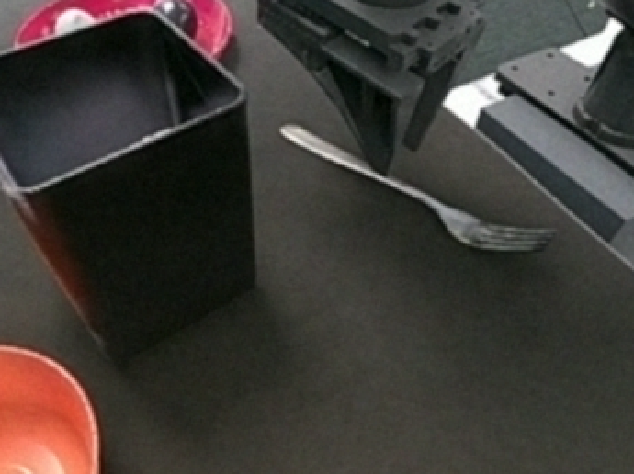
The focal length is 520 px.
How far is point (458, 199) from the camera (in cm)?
35.5
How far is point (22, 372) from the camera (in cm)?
24.1
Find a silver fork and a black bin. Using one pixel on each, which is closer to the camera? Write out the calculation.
Silver fork: at (528, 243), depth ≈ 30.5 cm
Black bin: at (52, 103), depth ≈ 26.1 cm
Compare the depths: 26.1 < 30.5
Answer: black bin
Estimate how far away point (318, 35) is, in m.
0.268
